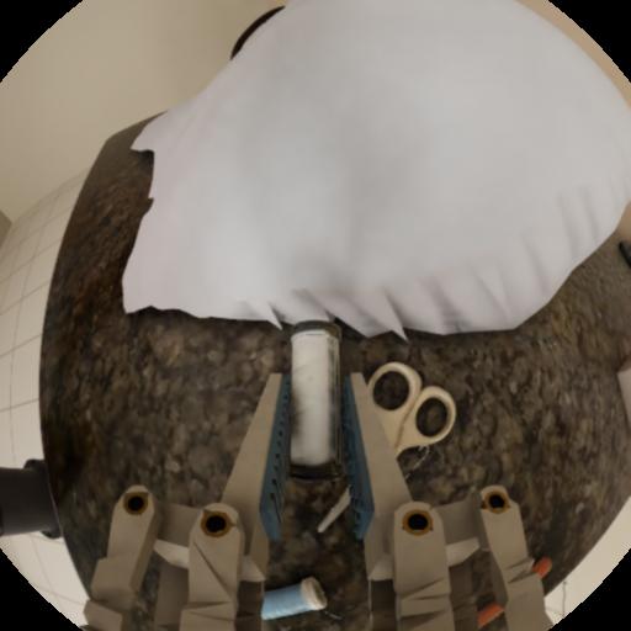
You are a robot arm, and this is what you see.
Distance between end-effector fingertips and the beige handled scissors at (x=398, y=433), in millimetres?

Distance is 64 millimetres.

